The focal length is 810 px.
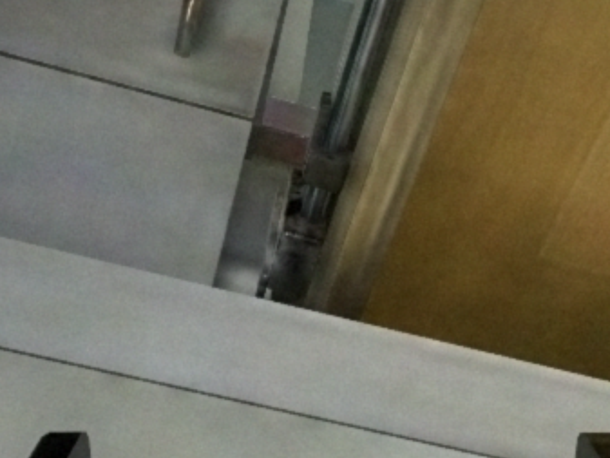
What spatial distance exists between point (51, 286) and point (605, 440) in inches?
4.87

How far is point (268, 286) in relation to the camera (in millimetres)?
286

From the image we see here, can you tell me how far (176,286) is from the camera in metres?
0.20

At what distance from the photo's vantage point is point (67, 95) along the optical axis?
32.6cm

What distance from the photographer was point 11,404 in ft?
0.57

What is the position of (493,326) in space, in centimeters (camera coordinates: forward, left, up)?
(35.7, -8.4, -4.4)

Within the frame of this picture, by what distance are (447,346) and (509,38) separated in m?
0.13

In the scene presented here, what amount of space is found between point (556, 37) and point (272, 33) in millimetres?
192

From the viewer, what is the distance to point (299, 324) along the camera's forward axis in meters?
0.20

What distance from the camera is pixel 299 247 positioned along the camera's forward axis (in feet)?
0.91

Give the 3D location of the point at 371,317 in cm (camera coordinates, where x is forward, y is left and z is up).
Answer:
(35.8, -3.0, -4.0)

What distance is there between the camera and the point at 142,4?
429mm

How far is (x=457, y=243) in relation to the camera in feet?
1.10

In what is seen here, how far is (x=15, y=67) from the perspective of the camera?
1.094 ft

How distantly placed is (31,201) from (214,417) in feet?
0.39

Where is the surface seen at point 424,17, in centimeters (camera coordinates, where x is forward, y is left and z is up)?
(20.2, -3.0, 5.2)

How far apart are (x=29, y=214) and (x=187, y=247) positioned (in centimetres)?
4.9
